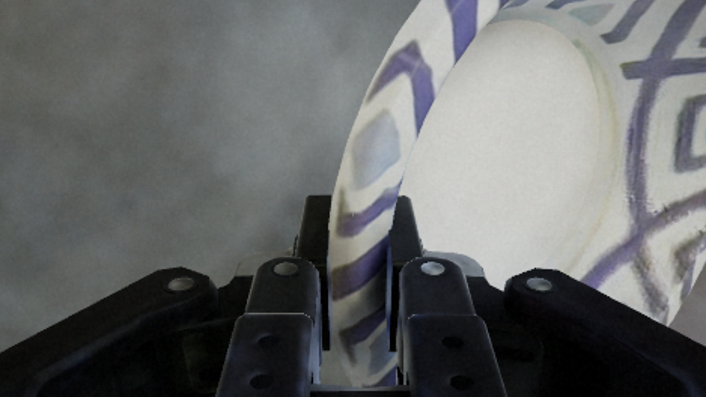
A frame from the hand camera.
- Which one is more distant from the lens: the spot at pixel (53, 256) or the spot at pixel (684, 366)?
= spot at pixel (53, 256)
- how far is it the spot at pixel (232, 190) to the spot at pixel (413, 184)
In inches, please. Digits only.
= 2.3
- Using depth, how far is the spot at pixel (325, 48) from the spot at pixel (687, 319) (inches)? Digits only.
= 7.9
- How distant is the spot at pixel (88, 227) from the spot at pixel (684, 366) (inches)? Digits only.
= 6.1
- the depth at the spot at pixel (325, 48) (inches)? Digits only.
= 8.5
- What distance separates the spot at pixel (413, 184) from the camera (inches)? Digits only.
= 7.7
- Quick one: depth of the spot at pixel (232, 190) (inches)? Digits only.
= 8.4
